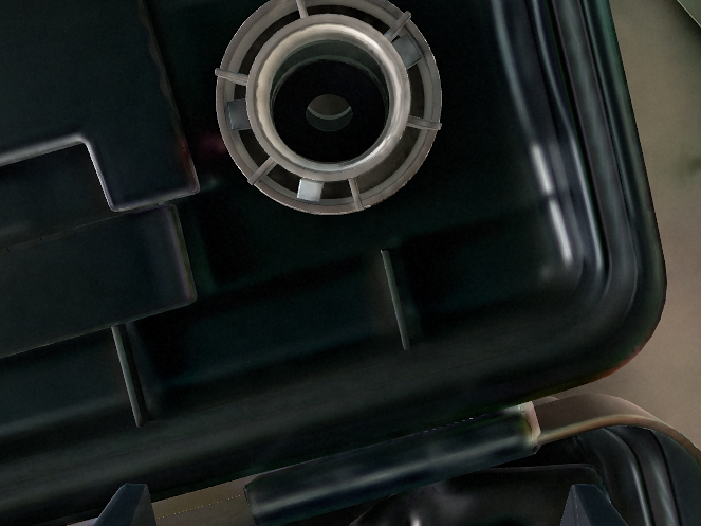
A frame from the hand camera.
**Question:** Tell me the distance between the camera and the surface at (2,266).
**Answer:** 0.202 meters

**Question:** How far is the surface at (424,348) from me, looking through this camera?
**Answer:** 0.209 meters

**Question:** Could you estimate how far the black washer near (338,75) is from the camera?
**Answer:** 0.184 meters

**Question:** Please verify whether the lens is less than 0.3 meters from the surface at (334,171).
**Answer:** yep

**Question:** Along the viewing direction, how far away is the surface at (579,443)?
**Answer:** 0.258 meters

